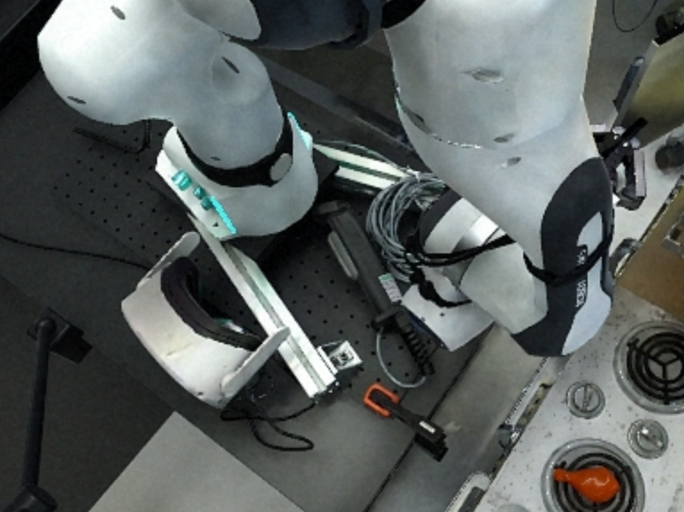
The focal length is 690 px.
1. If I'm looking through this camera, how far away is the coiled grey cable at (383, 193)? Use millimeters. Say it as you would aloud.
Eight hundred eighty-seven millimetres
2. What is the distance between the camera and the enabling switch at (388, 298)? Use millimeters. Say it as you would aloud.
Eight hundred fifty-one millimetres
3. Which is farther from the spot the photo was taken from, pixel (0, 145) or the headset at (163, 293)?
Pixel (0, 145)
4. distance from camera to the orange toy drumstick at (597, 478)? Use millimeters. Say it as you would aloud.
Eight hundred seventy-two millimetres
